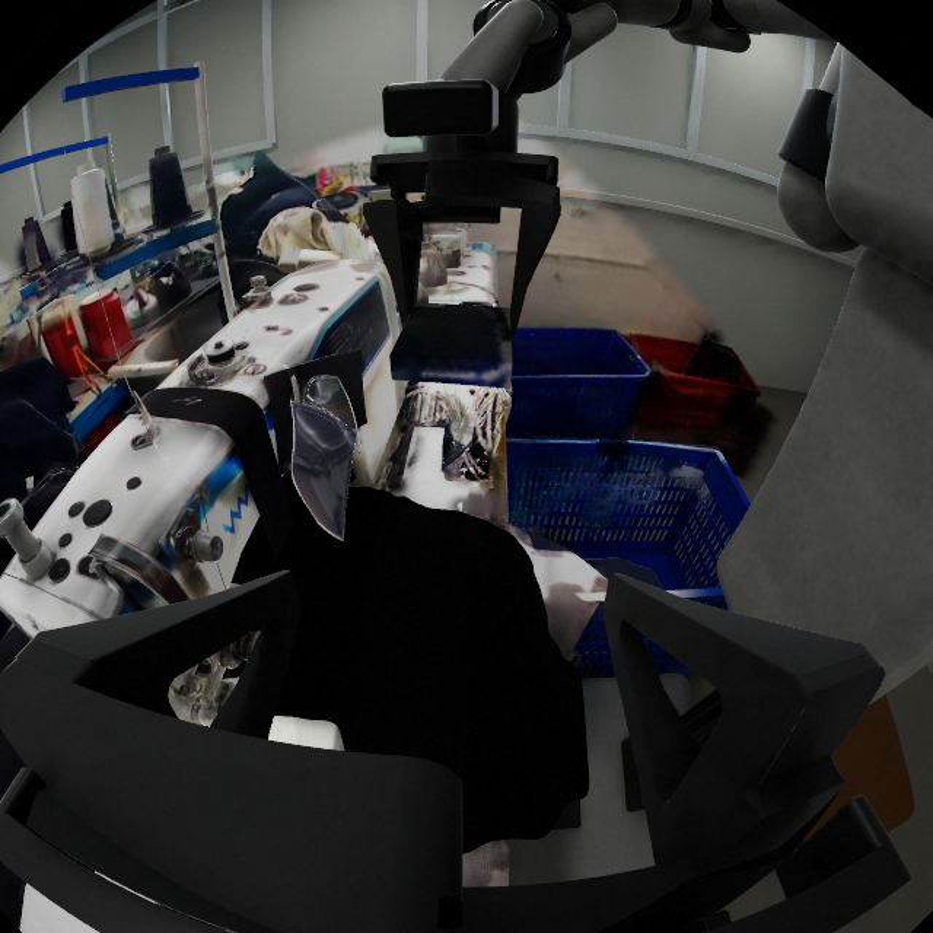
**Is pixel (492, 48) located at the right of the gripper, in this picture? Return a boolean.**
true

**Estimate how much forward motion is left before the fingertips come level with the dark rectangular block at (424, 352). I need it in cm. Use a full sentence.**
Along where the gripper points, the separation between its tips and the dark rectangular block at (424, 352) is 11.3 centimetres.

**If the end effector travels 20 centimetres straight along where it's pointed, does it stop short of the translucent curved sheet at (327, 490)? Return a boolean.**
false

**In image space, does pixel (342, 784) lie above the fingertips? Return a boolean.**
False.

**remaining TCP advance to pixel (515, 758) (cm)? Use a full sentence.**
In the pointing direction, the distance still to close between the jaws and pixel (515, 758) is 8.4 centimetres.

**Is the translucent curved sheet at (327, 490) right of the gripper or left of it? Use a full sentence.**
The translucent curved sheet at (327, 490) lies to the gripper's left.

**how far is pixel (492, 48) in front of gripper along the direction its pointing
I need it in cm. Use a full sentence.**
Pixel (492, 48) lies ahead of the gripper tips, along the gripper axis, by 13.0 centimetres.

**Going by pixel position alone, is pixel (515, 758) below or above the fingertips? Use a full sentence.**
Pixel (515, 758) appears below the fingertips in the picture.

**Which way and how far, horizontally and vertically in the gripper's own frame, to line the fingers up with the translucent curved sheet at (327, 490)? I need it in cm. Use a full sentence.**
The sideways and vertical offset from the gripper's axis to the translucent curved sheet at (327, 490) is 8.4 centimetres left and 3.3 centimetres down.

